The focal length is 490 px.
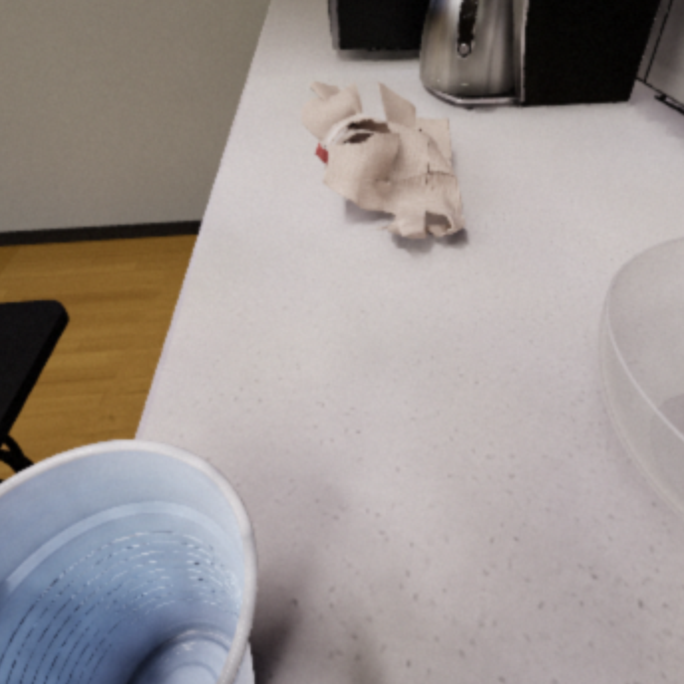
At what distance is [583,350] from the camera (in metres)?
0.335

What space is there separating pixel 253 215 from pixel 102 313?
1418mm

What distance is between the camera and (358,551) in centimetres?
25.6

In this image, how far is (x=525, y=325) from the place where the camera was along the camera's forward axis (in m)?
0.355

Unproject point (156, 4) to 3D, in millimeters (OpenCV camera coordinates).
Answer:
(-568, -1033, 1401)

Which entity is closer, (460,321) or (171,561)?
(171,561)

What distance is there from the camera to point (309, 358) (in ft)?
1.128

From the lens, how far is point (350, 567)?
0.825 ft

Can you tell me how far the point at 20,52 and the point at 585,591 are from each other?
1.975 metres

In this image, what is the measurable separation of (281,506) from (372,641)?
7.6 cm

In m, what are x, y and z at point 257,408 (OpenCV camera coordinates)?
(-0.052, 0.039, 0.318)

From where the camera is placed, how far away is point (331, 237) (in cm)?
44.4

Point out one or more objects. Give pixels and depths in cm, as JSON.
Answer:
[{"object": "crumpled beige wad", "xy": [374, 175], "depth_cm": 42.6}, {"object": "steel coffee carafe", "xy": [482, 26], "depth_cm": 59.1}]

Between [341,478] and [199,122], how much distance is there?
5.597 feet

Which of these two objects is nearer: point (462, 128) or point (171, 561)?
point (171, 561)

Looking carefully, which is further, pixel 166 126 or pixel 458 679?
pixel 166 126

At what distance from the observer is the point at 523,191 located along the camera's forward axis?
48.6 centimetres

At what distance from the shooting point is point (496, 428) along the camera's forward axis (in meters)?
0.298
